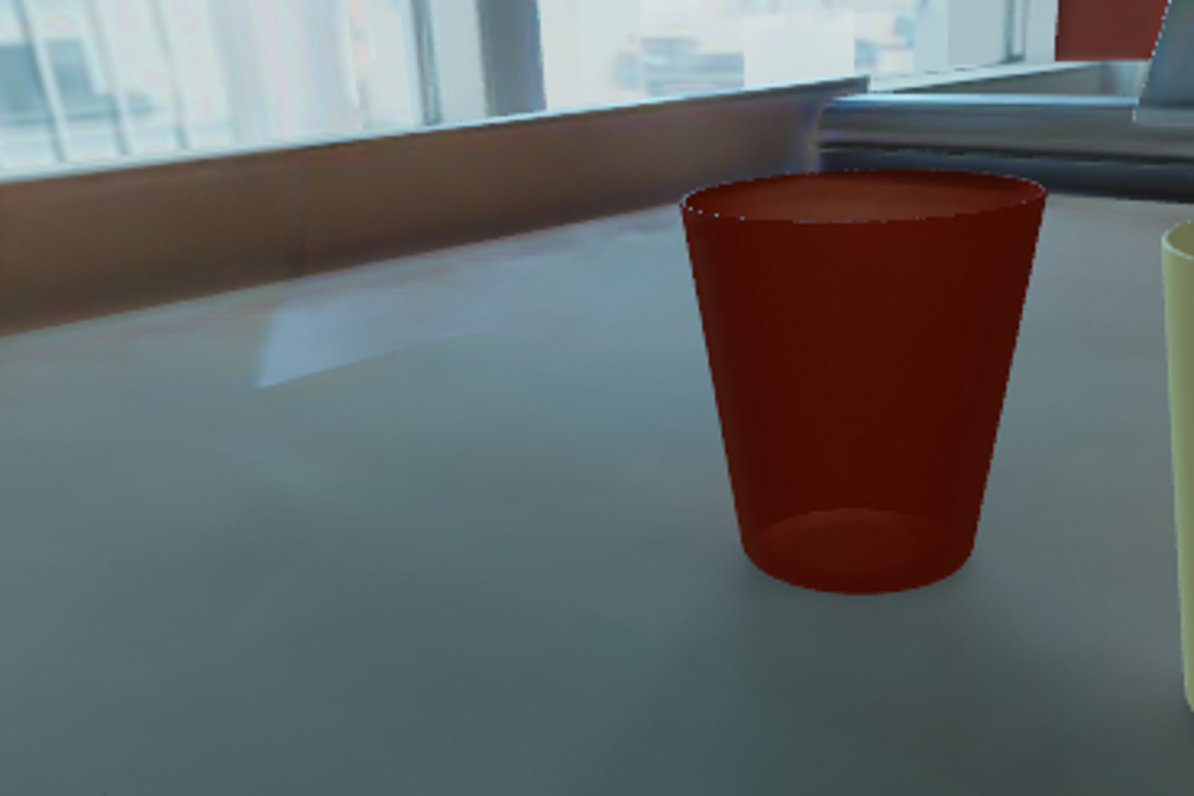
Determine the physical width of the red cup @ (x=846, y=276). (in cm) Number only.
6.2
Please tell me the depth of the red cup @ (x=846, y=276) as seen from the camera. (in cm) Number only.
22.9
